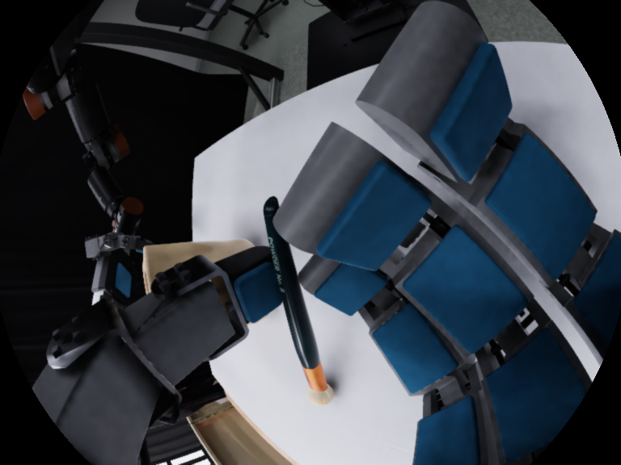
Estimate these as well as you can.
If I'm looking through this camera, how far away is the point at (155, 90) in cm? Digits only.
79.7

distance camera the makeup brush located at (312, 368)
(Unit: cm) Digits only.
11.6

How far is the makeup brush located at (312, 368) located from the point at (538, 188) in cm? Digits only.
13.7

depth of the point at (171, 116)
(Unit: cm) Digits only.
91.3

